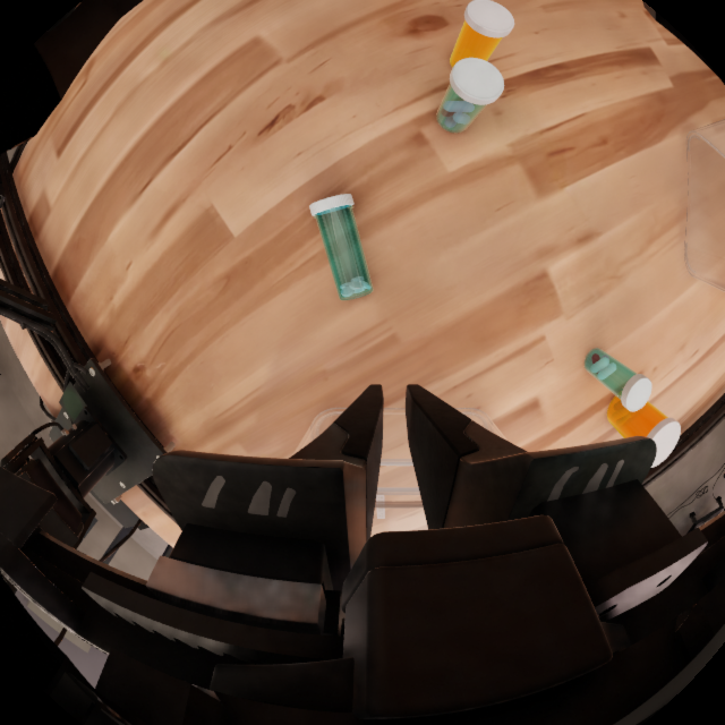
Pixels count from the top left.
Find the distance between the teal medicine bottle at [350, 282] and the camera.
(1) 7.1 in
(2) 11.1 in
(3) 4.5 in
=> (1) 7.1 in
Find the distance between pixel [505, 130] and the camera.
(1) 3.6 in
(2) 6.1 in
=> (2) 6.1 in
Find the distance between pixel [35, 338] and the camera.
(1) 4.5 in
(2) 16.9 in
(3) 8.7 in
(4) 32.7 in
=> (3) 8.7 in
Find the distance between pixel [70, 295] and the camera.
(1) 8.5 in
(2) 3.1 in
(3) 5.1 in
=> (1) 8.5 in
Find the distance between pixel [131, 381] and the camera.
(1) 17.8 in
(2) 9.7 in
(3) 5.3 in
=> (2) 9.7 in
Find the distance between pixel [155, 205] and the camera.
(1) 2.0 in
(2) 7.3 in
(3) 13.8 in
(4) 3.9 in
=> (2) 7.3 in
